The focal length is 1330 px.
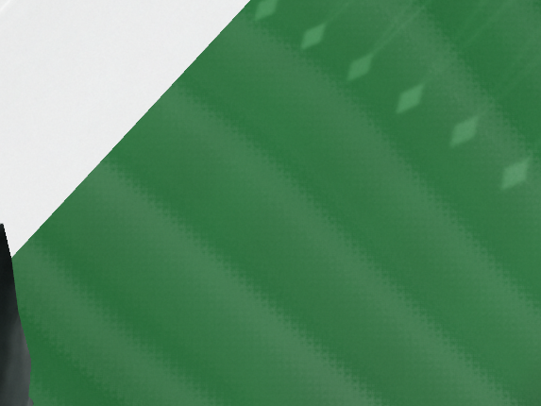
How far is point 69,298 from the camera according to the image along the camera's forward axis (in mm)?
256

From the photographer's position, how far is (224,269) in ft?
0.794

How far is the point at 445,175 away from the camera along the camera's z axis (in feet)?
0.752

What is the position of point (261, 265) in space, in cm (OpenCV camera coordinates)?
(-0.2, 1.1, 23.8)

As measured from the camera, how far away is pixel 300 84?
25.6 centimetres

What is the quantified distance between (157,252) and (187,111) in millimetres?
31

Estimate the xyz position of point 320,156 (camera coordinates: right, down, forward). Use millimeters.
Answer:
(9, -9, 245)

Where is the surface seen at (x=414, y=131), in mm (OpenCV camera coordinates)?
(26, -13, 237)

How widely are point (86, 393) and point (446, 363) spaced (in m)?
0.069

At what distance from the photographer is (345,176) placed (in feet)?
0.787

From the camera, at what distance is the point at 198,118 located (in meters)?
0.263

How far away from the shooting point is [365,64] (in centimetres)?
25.1

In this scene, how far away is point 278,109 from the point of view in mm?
256

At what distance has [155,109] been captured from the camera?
26.9 cm
